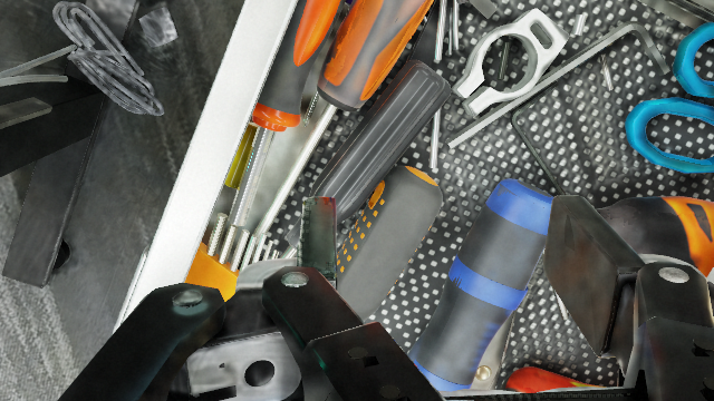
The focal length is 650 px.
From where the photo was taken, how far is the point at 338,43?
27.9 cm

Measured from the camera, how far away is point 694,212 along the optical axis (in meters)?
0.30

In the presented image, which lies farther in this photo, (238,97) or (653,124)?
(653,124)

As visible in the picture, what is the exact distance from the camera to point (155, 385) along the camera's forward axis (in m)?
0.09

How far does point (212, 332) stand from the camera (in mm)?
107

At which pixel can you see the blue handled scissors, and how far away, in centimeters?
(668, 159), 31.6 centimeters

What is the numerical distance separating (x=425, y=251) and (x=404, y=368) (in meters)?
0.25

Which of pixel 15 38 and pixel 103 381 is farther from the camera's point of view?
pixel 15 38

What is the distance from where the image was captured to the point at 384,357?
9.0 cm

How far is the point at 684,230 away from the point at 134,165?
36.71 inches

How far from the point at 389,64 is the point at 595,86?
0.10 m

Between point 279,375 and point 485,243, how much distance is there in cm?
20.2

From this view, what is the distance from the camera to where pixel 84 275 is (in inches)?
43.97

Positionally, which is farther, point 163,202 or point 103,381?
point 163,202

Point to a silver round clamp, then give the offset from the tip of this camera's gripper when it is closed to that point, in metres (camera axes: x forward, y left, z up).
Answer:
(549,47), offset (0.126, -0.065, 0.076)

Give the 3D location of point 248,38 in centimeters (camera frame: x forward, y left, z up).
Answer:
(24.6, 4.1, 6.1)

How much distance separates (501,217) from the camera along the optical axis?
11.79 inches

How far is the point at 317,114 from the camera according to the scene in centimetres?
31.3

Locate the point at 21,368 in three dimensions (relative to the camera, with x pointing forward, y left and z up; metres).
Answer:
(1.156, 0.592, -0.296)
